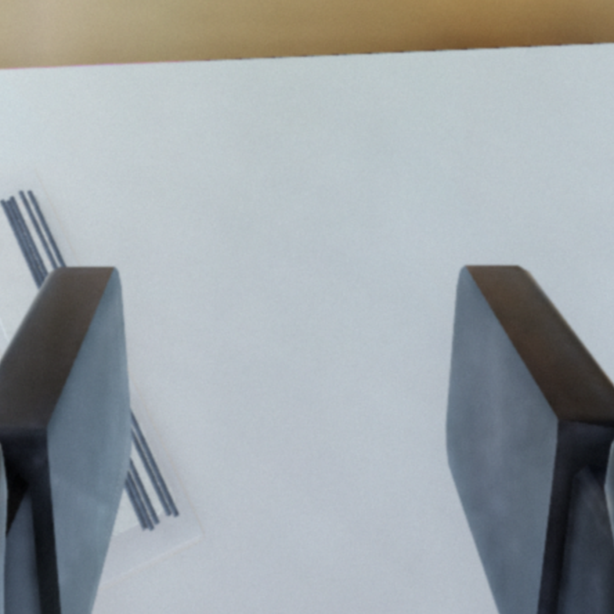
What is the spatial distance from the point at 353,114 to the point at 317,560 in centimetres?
7.6

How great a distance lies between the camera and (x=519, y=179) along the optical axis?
0.561ft

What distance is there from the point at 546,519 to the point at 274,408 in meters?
0.09

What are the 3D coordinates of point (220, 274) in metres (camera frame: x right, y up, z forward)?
(-0.014, 0.005, 0.162)

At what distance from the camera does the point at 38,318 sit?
8.4cm

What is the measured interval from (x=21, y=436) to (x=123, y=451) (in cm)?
3.5

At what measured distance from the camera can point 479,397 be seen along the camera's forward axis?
0.298ft

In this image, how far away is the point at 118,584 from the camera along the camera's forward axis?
143 millimetres

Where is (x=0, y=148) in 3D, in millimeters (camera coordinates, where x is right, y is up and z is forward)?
(-52, 27, 170)

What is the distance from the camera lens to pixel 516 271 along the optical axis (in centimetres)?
9.7

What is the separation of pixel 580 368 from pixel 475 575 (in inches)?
3.05

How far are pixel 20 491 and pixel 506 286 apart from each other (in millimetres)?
48

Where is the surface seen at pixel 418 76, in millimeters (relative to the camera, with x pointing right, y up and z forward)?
(20, 41, 179)

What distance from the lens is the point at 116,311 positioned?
9.8 centimetres

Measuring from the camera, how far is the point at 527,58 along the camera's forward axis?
181 millimetres

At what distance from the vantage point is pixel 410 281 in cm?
16.3

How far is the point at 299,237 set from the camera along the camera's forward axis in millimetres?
165
